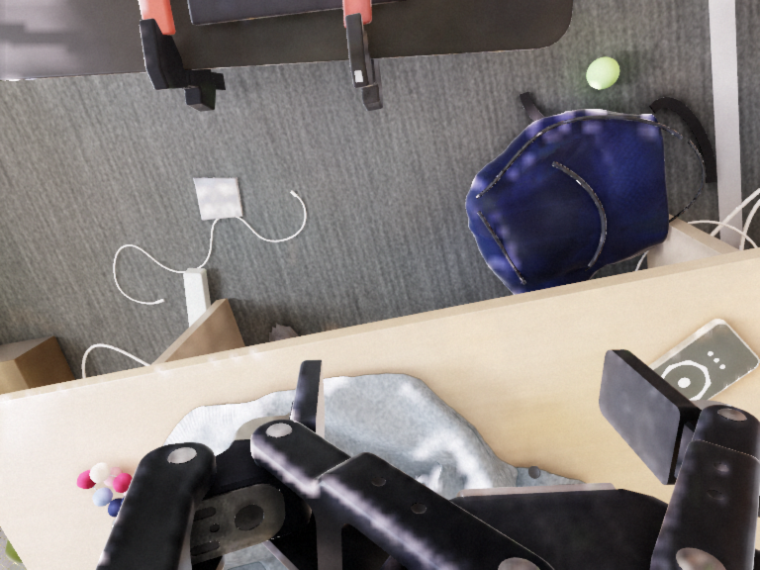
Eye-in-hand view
Camera frame question: should the TCP go up or down to point at pixel (x=344, y=33)? Reply in plain English. It has to go up to point at pixel (x=344, y=33).
Tell me the distance from the viewpoint to pixel (x=249, y=6). [mm] Reply in plain English. Estimated at 462 millimetres.
Tell me the sideways distance I'd have to cover to line up with pixel (x=220, y=30). [mm] Reply in plain English. Roughly 146 millimetres to the left for pixel (x=220, y=30).
In the gripper's own frame, what is the left/right and up/down move toward pixel (x=249, y=6)? [mm] Reply in plain English. Translate 115 millimetres to the left and 176 millimetres up.
How far forward is pixel (x=220, y=30), measured from the fingertips along where the gripper points? [mm] Reply in plain English. Approximately 382 millimetres.
How far does the arm still need to advance before the fingertips are even with pixel (x=344, y=33)? [mm] Reply in plain English. 364 millimetres or so.
Determine the left-right offset of pixel (x=344, y=33) from the fingertips. [mm] Reply in plain English. Approximately 32 millimetres to the left.
